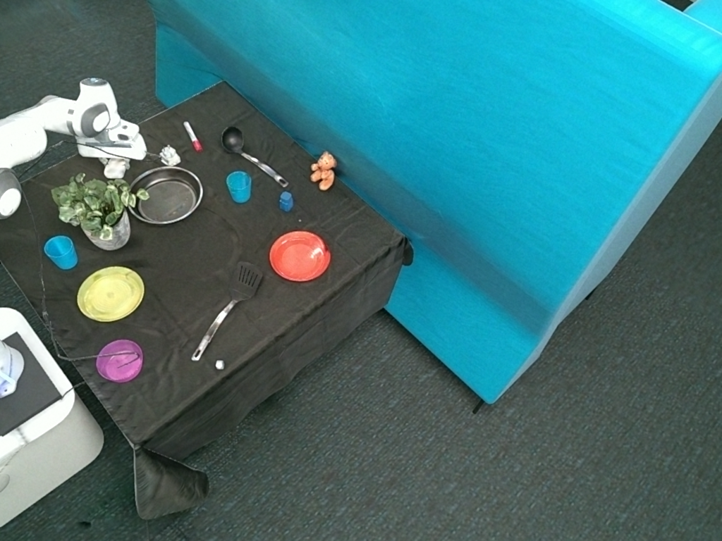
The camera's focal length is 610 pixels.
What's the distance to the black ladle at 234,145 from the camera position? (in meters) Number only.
2.13
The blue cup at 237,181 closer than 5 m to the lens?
Yes.
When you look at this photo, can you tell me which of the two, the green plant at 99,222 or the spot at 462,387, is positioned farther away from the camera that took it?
spot at 462,387
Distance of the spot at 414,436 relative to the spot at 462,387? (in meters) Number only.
0.27
